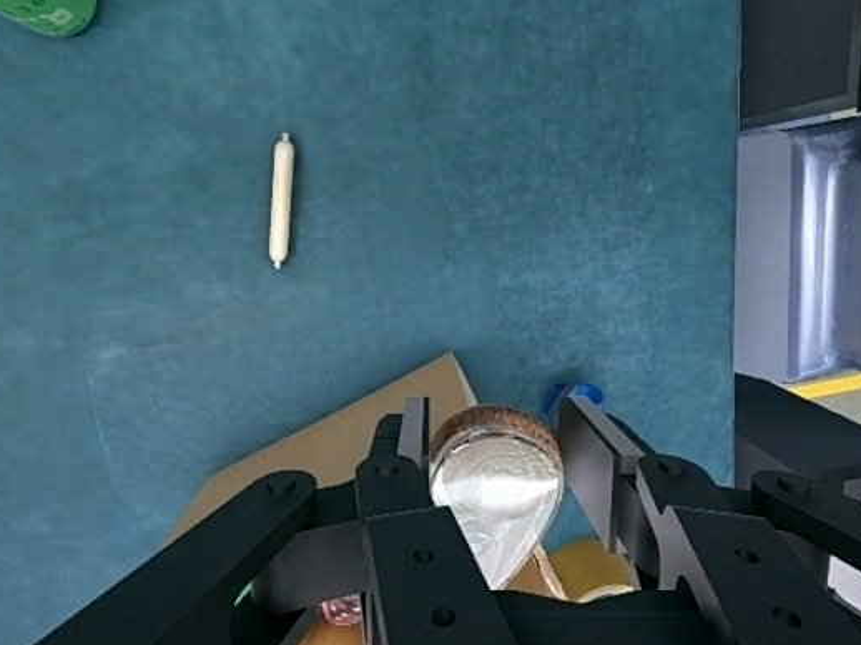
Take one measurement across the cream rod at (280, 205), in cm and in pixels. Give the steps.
Actual span ≈ 9.8 cm
Edge pixels: (277, 268), (285, 133)
Span in pixels = √((285 − 277)² + (268 − 133)²) = 135 px
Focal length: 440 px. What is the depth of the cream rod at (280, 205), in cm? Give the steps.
Distance = focal length × actual span ÷ span in pixels = 440 × 9.8 ÷ 135 = 31.9 cm
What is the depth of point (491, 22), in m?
0.321
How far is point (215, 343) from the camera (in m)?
0.347
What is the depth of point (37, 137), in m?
0.307
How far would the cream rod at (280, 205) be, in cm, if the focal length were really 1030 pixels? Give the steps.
Distance = focal length × actual span ÷ span in pixels = 1030 × 9.8 ÷ 135 = 74.8 cm
